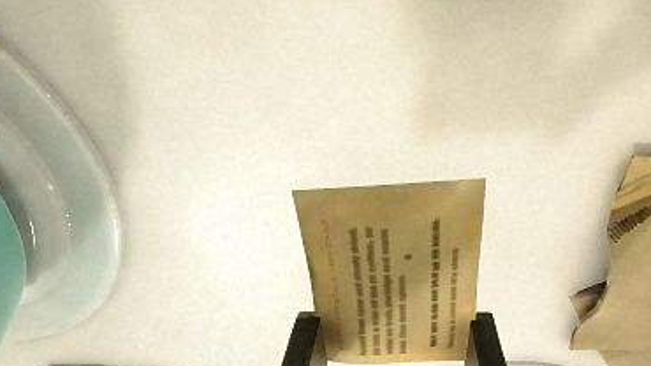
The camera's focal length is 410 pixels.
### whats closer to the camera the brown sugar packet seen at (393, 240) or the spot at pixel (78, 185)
brown sugar packet seen at (393, 240)

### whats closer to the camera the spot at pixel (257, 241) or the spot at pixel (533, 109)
spot at pixel (533, 109)

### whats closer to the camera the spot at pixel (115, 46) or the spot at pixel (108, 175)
spot at pixel (115, 46)

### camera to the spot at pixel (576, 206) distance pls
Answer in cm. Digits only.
16.0

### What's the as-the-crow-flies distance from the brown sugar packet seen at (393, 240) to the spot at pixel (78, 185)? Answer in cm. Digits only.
15.3

